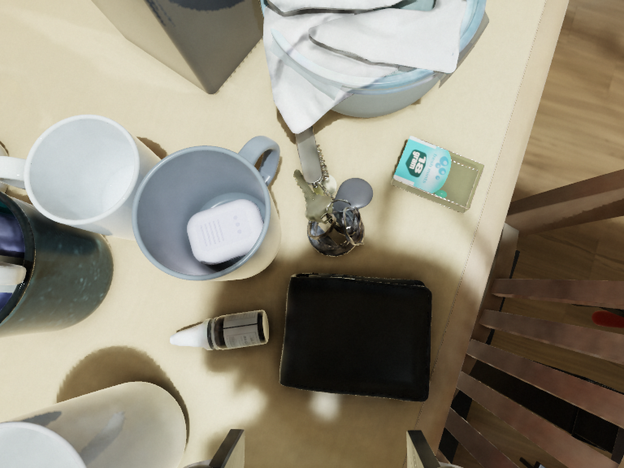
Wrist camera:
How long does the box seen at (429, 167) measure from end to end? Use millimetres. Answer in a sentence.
The estimated length of the box seen at (429, 167) is 69 millimetres.

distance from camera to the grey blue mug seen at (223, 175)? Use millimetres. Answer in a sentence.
The image puts the grey blue mug seen at (223, 175) at a depth of 279 millimetres.

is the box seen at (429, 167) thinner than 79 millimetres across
Yep

